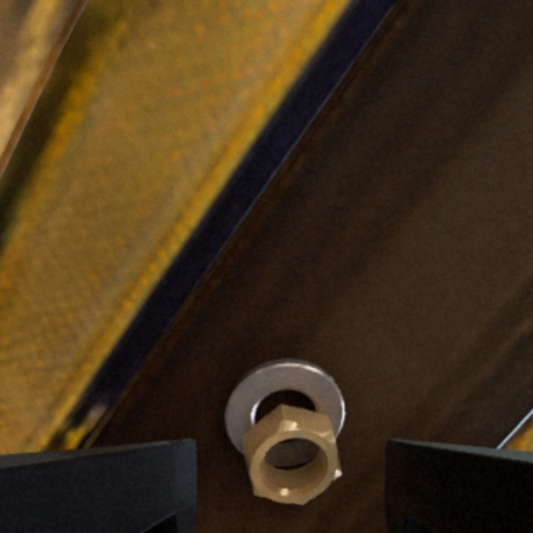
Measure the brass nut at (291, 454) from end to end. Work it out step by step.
Actual span ~ 1.9 cm
Edge pixels: (279, 405), (303, 504)
Span in pixels = sqrt((303 - 279)**2 + (504 - 405)**2) = 102 px
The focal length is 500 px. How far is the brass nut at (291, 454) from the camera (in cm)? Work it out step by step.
Depth = focal length * actual span / span in pixels = 500 * 1.9 / 102 = 9.3 cm
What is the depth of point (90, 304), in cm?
9.6
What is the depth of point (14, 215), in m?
0.089
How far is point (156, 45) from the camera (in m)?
0.083
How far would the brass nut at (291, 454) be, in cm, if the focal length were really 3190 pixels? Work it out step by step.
Depth = focal length * actual span / span in pixels = 3190 * 1.9 / 102 = 59.4 cm
